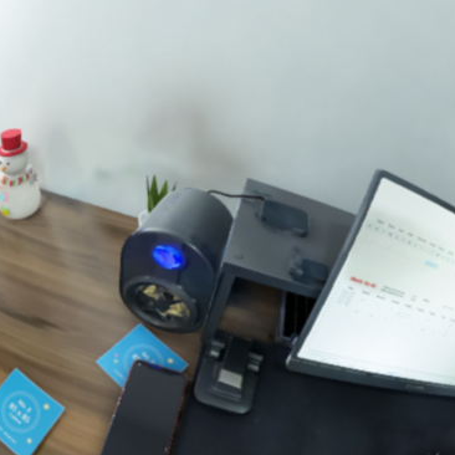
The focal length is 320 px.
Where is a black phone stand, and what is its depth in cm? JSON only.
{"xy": [225, 376], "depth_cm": 38.2}
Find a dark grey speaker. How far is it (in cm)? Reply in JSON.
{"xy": [164, 264], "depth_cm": 34.0}
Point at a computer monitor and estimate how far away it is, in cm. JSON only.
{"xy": [440, 321], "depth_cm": 33.8}
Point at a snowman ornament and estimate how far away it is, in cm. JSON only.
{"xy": [14, 199], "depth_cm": 46.5}
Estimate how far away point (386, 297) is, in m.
0.322
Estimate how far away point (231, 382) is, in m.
0.378
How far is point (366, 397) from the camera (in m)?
0.441
